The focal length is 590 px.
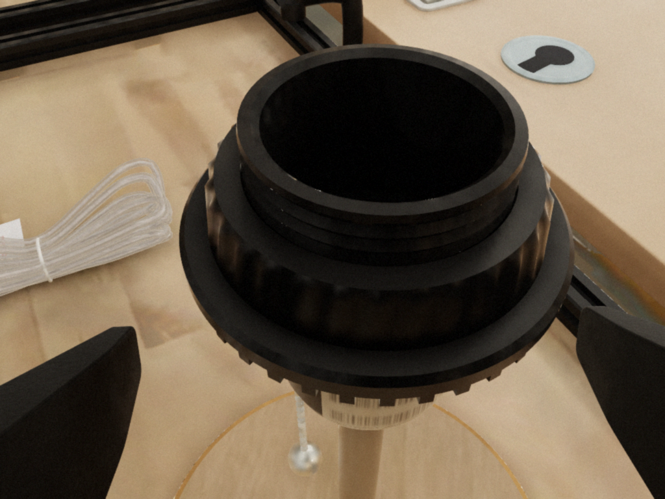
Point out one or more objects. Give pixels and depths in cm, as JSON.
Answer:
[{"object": "bundled clear lamp cord", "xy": [16, 266], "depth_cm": 31.8}, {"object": "lamp stand", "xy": [358, 201], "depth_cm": 6.2}]

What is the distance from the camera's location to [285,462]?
0.758 ft

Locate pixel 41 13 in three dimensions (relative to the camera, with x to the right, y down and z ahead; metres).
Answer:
(-0.255, -0.207, 0.522)

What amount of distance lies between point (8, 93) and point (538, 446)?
0.450 meters

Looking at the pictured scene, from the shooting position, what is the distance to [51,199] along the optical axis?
0.383 m

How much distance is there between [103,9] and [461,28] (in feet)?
1.074

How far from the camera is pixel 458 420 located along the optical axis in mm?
244

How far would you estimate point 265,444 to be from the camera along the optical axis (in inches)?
9.29

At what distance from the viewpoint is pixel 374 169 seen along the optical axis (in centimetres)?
9.8

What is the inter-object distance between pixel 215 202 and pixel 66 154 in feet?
1.267

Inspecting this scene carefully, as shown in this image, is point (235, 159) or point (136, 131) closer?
point (235, 159)

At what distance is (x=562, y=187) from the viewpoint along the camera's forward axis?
0.393m

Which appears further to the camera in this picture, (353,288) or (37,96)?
(37,96)

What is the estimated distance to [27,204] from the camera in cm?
37.9

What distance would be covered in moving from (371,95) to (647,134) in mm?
408

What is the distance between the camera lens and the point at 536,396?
289 mm

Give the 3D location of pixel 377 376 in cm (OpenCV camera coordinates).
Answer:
(0.5, 1.4, 6.7)

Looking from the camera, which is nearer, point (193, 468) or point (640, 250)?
point (193, 468)
